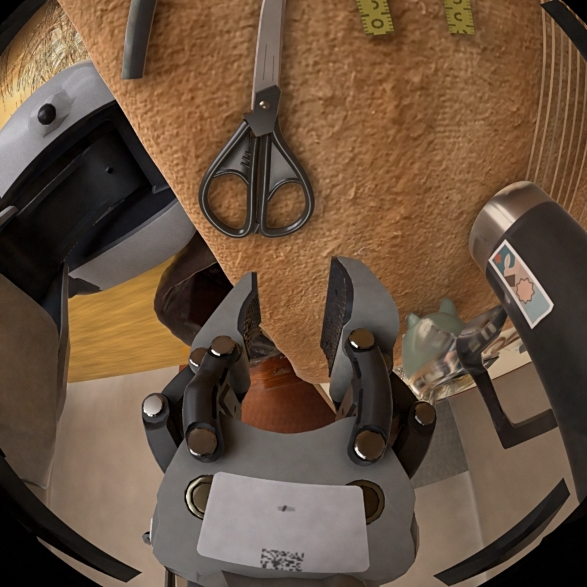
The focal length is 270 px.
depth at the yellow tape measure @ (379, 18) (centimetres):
7.6
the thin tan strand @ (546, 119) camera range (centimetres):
10.8
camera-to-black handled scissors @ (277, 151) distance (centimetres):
13.0
